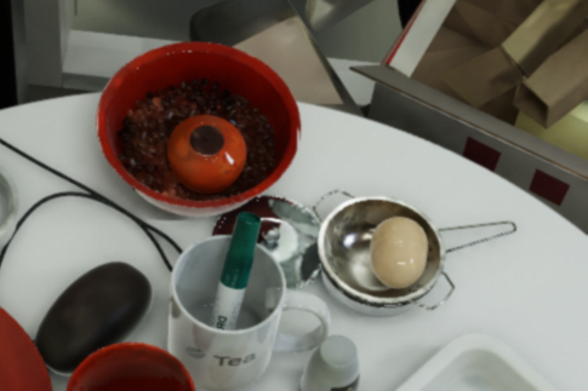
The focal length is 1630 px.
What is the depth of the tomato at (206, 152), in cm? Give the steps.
Real size: about 6.3 cm
Edges: (178, 124), (233, 180)
Size in the image = sqrt((233 - 178)^2 + (180 - 124)^2) = 78 px
Distance from the camera = focal length * real size / size in the image = 1630 * 6.3 / 78 = 131.7 cm
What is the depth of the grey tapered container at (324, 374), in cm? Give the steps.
Real size: about 4.2 cm
Edges: (303, 374), (358, 380)
Size in the image = sqrt((358 - 303)^2 + (380 - 374)^2) = 55 px
Distance from the camera = focal length * real size / size in the image = 1630 * 4.2 / 55 = 124.5 cm
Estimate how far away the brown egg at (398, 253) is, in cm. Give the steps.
Real size: about 5.8 cm
Edges: (398, 216), (398, 288)
Size in the image = 288 - 216 = 72 px
Distance from the camera = focal length * real size / size in the image = 1630 * 5.8 / 72 = 131.3 cm
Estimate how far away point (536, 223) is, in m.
1.325
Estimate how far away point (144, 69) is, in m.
1.321
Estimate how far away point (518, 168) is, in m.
1.583
